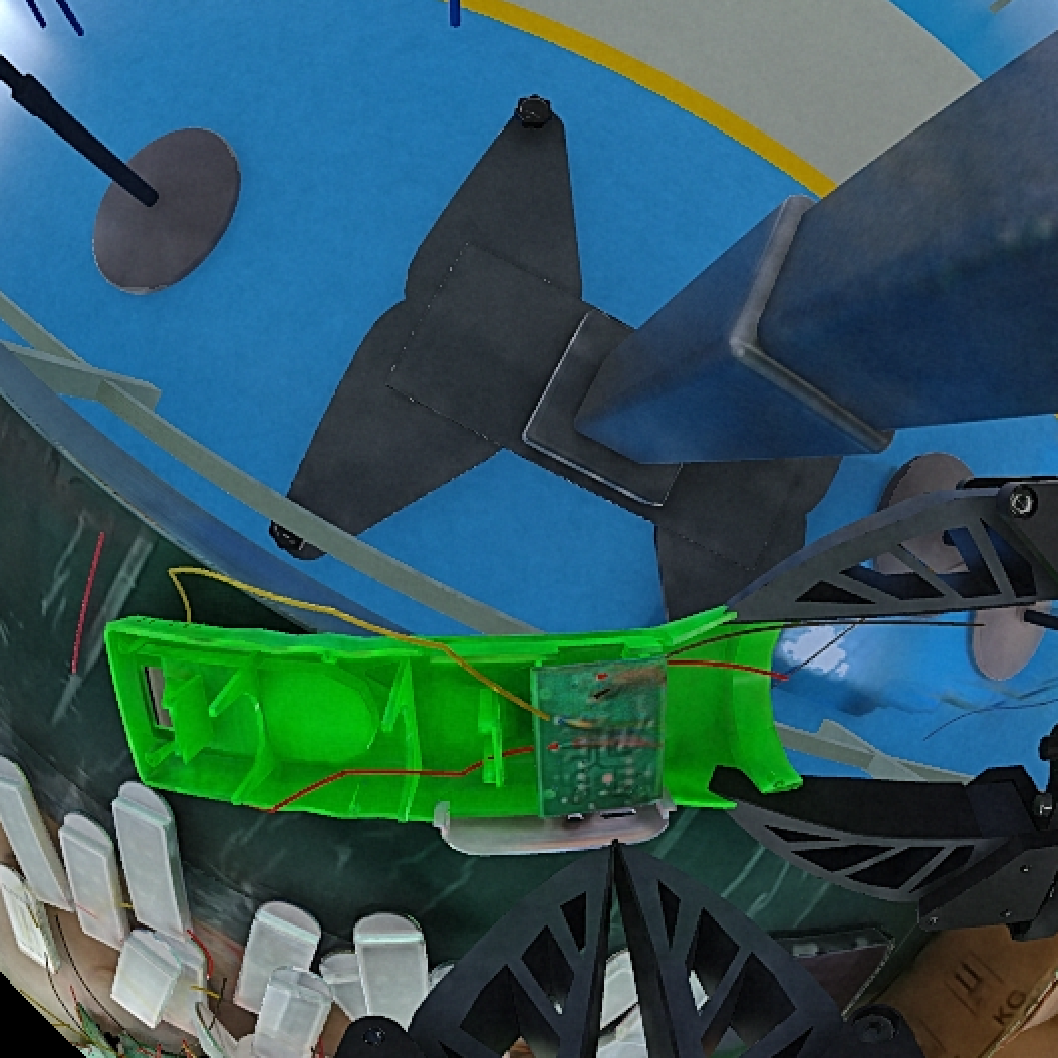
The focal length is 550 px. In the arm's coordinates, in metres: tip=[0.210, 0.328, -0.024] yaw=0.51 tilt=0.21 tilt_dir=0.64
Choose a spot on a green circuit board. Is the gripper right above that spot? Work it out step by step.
Green circuit board: at (615, 711)
Going straight down, the gripper lands at: (599, 796)
Gap right in the image ~ 0.001 m
Gap up in the image ~ 0.027 m
Image right, in the arm's axes = (cos(yaw), sin(yaw)) = (cos(0.51), sin(0.51)) = (0.873, 0.488)
Image up, in the arm's axes = (-sin(yaw), cos(yaw)) = (-0.488, 0.873)
Move = gap right * image right + gap up * image up = 0.001 * (0.873, 0.488) + 0.027 * (-0.488, 0.873) = (-0.012, 0.024) m
New position = tip + move = (0.210, 0.328) + (-0.012, 0.024) = (0.198, 0.352) m
Distance to move = sqrt((-0.012)**2 + 0.024**2) = 0.027 m
Lined up (within 0.02 m)? 0.027 >= 0.02, so no
